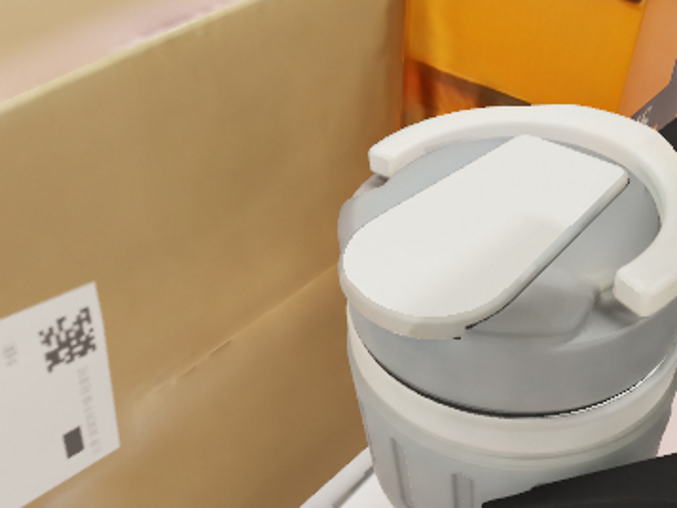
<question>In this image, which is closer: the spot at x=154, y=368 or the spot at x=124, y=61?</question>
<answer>The spot at x=124, y=61 is the nearer one.</answer>
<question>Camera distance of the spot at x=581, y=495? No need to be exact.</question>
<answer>Somewhere near 6 inches.</answer>
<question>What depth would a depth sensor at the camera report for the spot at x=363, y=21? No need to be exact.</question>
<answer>Depth: 9 inches.</answer>
